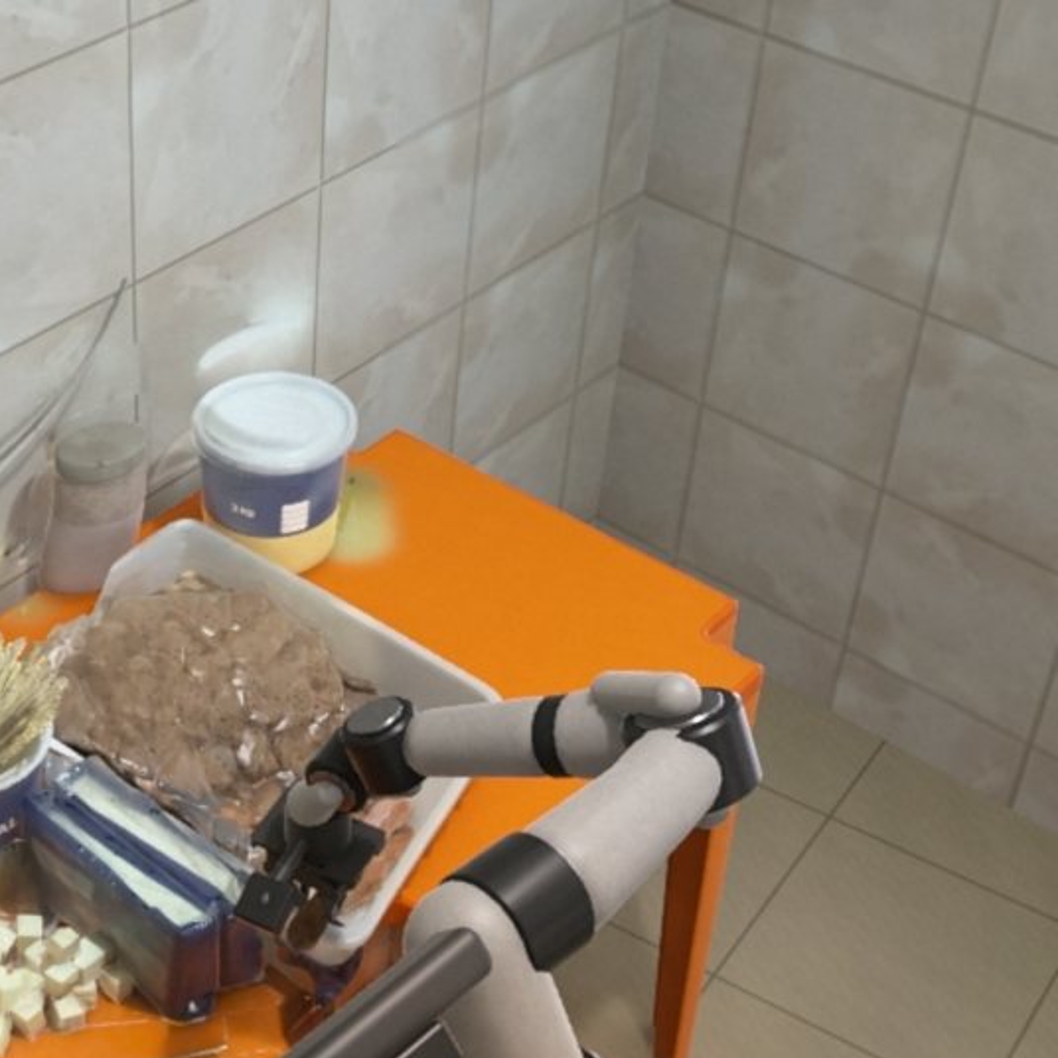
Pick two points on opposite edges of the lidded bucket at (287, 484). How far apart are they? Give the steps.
Actual span ≈ 17.0 cm
Edge pixels: (199, 453), (343, 483)
Apparent span = √((343 − 199)² + (483 − 453)²) = 147 px
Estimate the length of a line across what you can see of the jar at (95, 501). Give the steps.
Actual span ≈ 19.9 cm
Edge pixels: (83, 593), (107, 420)
Apparent span = √((107 − 83)² + (593 − 420)²) = 175 px
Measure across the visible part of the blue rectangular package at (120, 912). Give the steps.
Actual span ≈ 23.9 cm
Edge pixels: (12, 838), (218, 980)
Apparent span = √((218 − 12)² + (980 − 838)²) = 250 px
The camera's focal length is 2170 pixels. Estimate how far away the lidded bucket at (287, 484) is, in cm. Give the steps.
Depth = focal length × actual span ÷ apparent span = 2170 × 17.0 ÷ 147 = 251.0 cm
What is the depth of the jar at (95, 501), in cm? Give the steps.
Depth = focal length × actual span ÷ apparent span = 2170 × 19.9 ÷ 175 = 246.8 cm
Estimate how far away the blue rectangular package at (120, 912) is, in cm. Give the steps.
Depth = focal length × actual span ÷ apparent span = 2170 × 23.9 ÷ 250 = 207.5 cm
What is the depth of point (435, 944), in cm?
125.3
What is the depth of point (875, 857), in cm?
315.2
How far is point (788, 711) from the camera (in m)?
3.40
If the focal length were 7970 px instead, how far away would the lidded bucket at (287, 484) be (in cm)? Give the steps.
Depth = focal length × actual span ÷ apparent span = 7970 × 17.0 ÷ 147 = 921.7 cm
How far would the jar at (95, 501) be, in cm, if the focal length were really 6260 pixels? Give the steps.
Depth = focal length × actual span ÷ apparent span = 6260 × 19.9 ÷ 175 = 711.9 cm
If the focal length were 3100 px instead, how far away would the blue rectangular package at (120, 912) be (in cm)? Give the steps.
Depth = focal length × actual span ÷ apparent span = 3100 × 23.9 ÷ 250 = 296.4 cm
